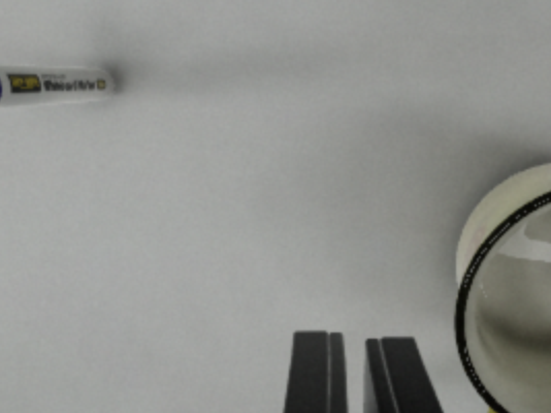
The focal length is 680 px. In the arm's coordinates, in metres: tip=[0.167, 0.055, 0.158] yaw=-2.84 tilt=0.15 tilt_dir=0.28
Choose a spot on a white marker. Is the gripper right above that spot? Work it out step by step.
White marker: at (73, 89)
Going straight down, the gripper lands at: (398, 179)
Offset right in the picture ≈ -0.133 m
Offset up in the picture ≈ 0.040 m
Picture right, in the arm's axes = (cos(yaw), sin(yaw)) = (cos(-2.84), sin(-2.84)) = (-0.955, -0.297)
Picture up, in the arm's axes = (-sin(yaw), cos(yaw)) = (0.297, -0.955)
Move = offset right × picture right + offset up × picture up = -0.133 × (-0.955, -0.297) + 0.040 × (0.297, -0.955) = (0.139, 0.001) m
New position = tip + move = (0.167, 0.055) + (0.139, 0.001) = (0.306, 0.056) m
Distance to move = √(0.139² + 0.001²) = 0.139 m
Lined up (within 0.02 m)? 0.139 ≥ 0.02, so no
